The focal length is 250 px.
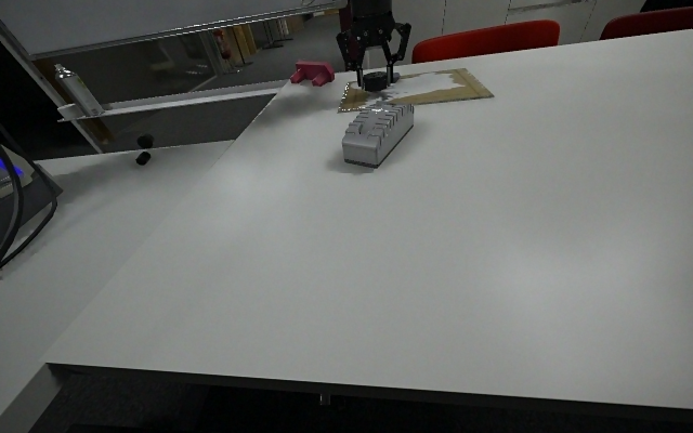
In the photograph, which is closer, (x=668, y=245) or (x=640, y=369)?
(x=640, y=369)

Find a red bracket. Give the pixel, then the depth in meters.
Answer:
[324,73], 0.664 meters

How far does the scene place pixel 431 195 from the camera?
0.28 metres

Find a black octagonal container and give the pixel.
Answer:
(376, 84)

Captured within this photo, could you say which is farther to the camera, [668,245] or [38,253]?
[38,253]

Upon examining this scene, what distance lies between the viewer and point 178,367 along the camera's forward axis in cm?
17.8

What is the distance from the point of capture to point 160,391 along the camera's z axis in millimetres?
852

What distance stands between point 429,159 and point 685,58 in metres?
0.60

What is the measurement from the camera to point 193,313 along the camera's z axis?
209 mm

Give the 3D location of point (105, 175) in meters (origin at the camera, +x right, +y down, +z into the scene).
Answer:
(-0.421, -0.071, 0.433)

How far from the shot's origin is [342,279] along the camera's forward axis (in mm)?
214

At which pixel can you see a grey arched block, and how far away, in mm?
(369, 134), 320 mm

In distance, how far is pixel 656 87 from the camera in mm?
406

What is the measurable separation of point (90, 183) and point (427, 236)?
0.55 m

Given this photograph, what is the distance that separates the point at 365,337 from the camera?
17.7cm

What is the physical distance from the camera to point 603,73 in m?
0.48

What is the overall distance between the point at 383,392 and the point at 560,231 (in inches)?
8.06

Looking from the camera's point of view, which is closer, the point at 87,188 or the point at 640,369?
the point at 640,369

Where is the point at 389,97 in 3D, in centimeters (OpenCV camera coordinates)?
(9.0, -25.0, 52.3)

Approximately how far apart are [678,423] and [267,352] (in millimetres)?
1108
